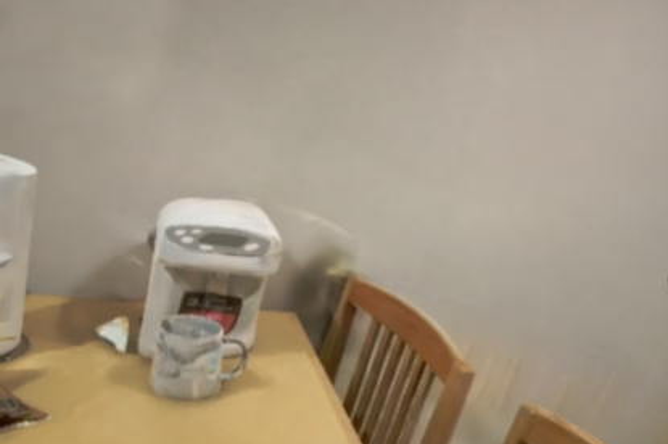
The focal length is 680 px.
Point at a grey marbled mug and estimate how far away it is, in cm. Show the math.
Position in the image: (182, 370)
Opposite edges: (154, 354), (245, 365)
Span in pixels = sqrt((245 - 154)^2 + (365 - 354)^2) = 92 px
Physical span ≈ 13.5 cm
Distance = focal length * physical span / span in pixels = 680 * 13.5 / 92 = 99.8 cm
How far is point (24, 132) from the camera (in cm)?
116.8
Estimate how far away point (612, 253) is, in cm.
168.5
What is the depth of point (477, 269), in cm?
157.3
